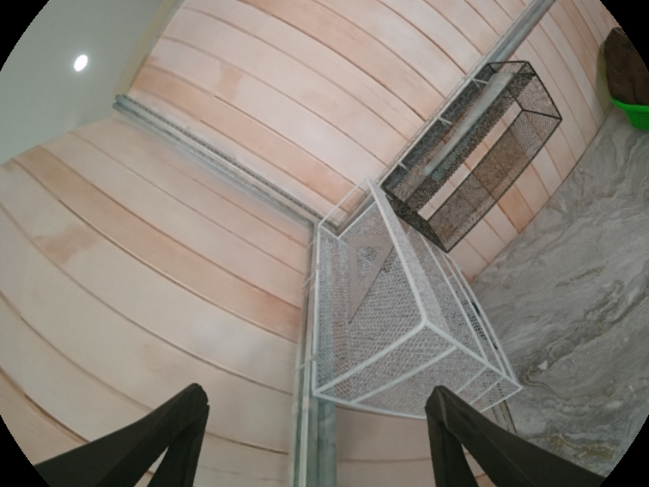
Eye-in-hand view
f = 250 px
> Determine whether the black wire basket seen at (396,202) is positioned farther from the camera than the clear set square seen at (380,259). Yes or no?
Yes.
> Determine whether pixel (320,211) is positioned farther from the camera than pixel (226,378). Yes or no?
Yes.
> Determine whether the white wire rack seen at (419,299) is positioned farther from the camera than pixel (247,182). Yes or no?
No.
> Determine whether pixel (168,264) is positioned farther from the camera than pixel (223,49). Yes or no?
No.
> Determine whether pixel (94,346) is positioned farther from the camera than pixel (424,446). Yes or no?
No.
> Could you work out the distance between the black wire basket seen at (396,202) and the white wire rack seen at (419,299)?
27.9 cm.
